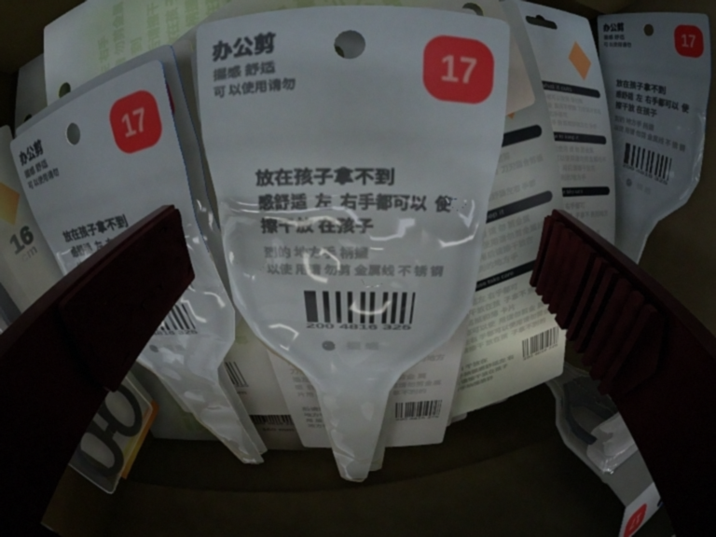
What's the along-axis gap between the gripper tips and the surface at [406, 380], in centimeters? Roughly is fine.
~3 cm

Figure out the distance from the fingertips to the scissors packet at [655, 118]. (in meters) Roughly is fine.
~0.19 m

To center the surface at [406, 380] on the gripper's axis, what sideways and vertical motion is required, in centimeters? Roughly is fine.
right: 2 cm and down: 9 cm

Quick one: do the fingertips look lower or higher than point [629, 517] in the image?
higher

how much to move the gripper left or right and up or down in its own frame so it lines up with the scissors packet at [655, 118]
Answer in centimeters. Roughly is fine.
right: 16 cm and up: 5 cm

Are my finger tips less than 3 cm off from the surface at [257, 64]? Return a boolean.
false

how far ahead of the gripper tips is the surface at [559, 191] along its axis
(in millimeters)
~56 mm

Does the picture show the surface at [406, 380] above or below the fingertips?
below

